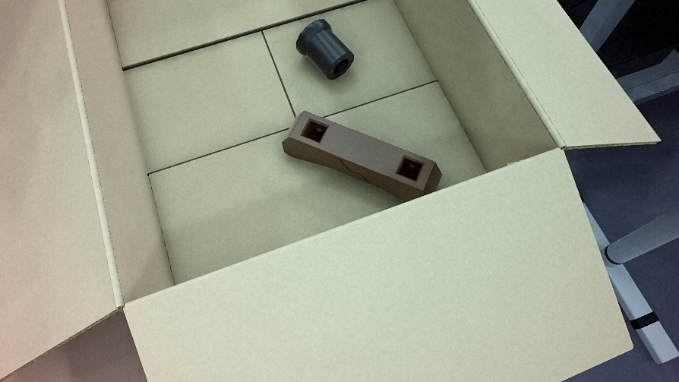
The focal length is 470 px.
- more remote of point (x=20, y=333) and point (x=656, y=203): Point (x=656, y=203).
- more remote of point (x=654, y=350) and point (x=222, y=6): Point (x=654, y=350).
- more remote of point (x=364, y=32) and point (x=560, y=364): Point (x=364, y=32).
- point (x=437, y=43) range from camera: 36.6 cm.
- Euclidean distance point (x=560, y=364) to point (x=654, y=350): 114.1 cm.
- d(point (x=20, y=333), point (x=222, y=6)): 29.7 cm.
- point (x=656, y=203) to point (x=437, y=43) straight line: 128.0 cm.
